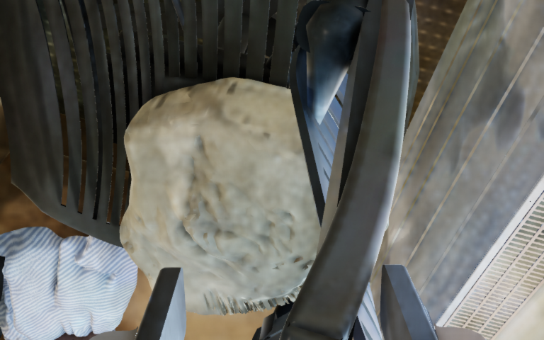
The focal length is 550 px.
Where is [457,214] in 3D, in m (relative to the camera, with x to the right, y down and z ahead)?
(0.206, 0.049, 0.615)

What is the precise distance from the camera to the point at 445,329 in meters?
0.13

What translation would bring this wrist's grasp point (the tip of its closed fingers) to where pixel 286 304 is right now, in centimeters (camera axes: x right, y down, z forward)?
(1.7, 15.3, 60.7)

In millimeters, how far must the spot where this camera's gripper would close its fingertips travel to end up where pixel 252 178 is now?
374

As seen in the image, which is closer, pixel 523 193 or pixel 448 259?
pixel 523 193

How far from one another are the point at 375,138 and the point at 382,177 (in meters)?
0.02

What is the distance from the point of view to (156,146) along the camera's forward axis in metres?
0.57

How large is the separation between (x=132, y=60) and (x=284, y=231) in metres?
0.25

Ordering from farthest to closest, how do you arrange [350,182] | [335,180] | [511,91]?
[511,91] → [335,180] → [350,182]

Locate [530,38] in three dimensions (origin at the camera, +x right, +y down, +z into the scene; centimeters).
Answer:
(25.4, -12.9, 54.6)

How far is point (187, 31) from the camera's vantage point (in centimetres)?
58.9

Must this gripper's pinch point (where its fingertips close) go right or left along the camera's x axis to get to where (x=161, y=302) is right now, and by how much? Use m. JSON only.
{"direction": "left", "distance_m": 0.031}

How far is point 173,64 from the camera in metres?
0.62

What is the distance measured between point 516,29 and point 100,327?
743 millimetres

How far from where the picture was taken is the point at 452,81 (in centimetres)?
77.0

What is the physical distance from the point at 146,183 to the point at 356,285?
483 mm

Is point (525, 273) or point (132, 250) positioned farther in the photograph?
point (132, 250)

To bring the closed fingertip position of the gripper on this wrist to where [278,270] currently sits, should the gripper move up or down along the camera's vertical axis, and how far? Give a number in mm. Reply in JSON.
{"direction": "down", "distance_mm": 76}

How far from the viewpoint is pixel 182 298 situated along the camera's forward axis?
0.521 ft

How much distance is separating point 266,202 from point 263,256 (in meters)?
0.08

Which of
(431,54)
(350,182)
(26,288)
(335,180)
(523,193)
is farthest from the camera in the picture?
(431,54)

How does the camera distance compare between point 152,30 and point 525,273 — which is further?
point 152,30

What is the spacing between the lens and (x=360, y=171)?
19.0cm

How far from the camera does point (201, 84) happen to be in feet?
2.05

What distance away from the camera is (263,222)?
1.874 ft

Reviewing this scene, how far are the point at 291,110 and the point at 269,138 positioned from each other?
2.18 inches

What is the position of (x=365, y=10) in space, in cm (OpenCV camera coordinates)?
(5.1, -8.6, 30.1)
